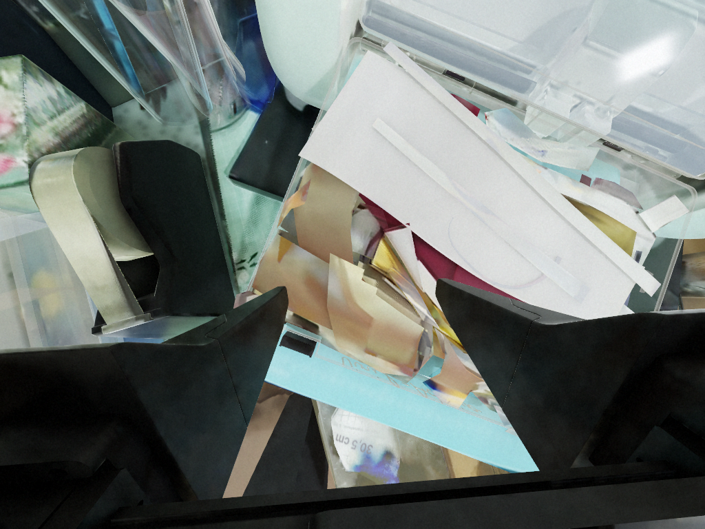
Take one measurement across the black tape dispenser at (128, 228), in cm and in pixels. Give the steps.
Actual size ~ 16.3 cm
Edges: (109, 148), (155, 338)
Size in pixels = sqrt((155 - 109)**2 + (338 - 148)**2) = 195 px
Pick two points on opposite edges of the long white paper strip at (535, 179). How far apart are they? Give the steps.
Actual size ~ 30.5 cm
Edges: (387, 44), (656, 290)
Size in pixels = sqrt((656 - 387)**2 + (290 - 44)**2) = 365 px
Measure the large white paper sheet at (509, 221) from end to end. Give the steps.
Actual size ~ 29.6 cm
Edges: (334, 101), (625, 300)
Size in pixels = sqrt((625 - 334)**2 + (300 - 101)**2) = 353 px
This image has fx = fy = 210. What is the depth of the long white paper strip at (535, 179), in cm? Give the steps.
Distance from the camera = focal length * actual size / size in pixels = 210 * 30.5 / 365 = 17.5 cm
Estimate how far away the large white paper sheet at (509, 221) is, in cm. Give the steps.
Distance from the camera = focal length * actual size / size in pixels = 210 * 29.6 / 353 = 17.6 cm
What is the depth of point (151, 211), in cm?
17.1
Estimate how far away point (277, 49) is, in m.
0.193
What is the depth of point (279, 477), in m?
0.467
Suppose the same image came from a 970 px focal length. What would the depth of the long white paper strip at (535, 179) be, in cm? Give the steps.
Distance from the camera = focal length * actual size / size in pixels = 970 * 30.5 / 365 = 81.1 cm
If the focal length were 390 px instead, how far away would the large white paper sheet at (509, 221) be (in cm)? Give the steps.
Distance from the camera = focal length * actual size / size in pixels = 390 * 29.6 / 353 = 32.7 cm
